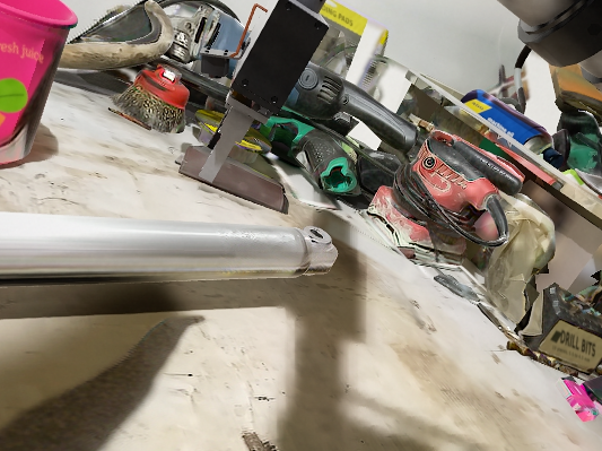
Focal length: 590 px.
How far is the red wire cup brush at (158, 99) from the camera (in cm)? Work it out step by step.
Physical size ≈ 6.9 cm
Edges: (145, 124), (175, 69)
Apparent size = √((175 - 145)² + (124 - 69)²) = 63 px
Depth = focal length · physical size / apparent size = 590 · 6.9 / 63 = 64.6 cm
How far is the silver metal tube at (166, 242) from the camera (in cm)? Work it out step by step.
Physical size ≈ 3.6 cm
Edges: (166, 220), (166, 281)
Apparent size = 281 - 220 = 61 px
Depth = focal length · physical size / apparent size = 590 · 3.6 / 61 = 34.8 cm
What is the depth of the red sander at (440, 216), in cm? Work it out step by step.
Physical size ≈ 12.2 cm
Edges: (403, 254), (482, 175)
Apparent size = √((482 - 403)² + (254 - 175)²) = 112 px
Depth = focal length · physical size / apparent size = 590 · 12.2 / 112 = 64.3 cm
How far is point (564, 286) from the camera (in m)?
0.65
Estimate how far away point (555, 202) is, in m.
0.68
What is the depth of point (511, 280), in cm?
65.5
